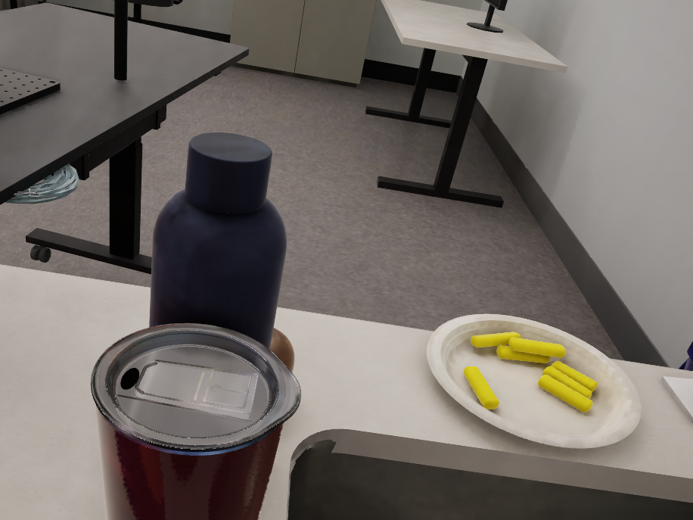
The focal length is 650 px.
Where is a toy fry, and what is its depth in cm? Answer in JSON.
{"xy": [537, 347], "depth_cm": 59.5}
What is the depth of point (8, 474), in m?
0.408
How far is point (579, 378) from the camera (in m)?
0.578
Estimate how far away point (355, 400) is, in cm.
52.3
